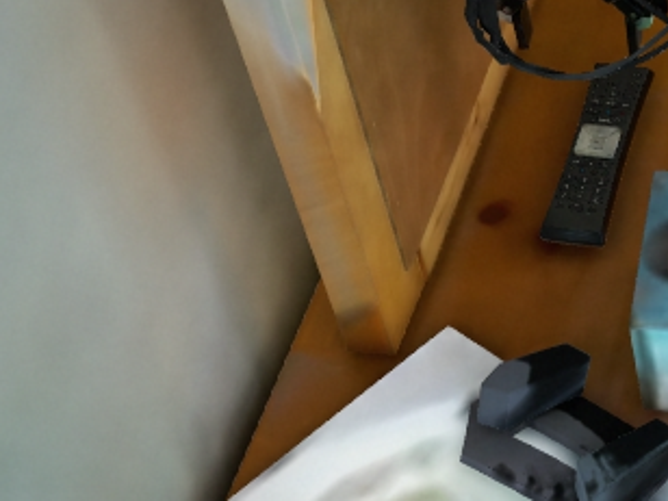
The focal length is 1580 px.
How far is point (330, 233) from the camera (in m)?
1.088
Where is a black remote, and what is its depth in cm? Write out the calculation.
Location: (593, 142)
Opposite edges: (570, 146), (626, 163)
Apparent size = sqrt((626 - 570)^2 + (163 - 146)^2) = 59 px
True size: about 4.7 cm
Distance = focal length * true size / apparent size = 1580 * 4.7 / 59 = 125.9 cm
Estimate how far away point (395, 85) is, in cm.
110.9
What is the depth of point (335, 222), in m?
1.077
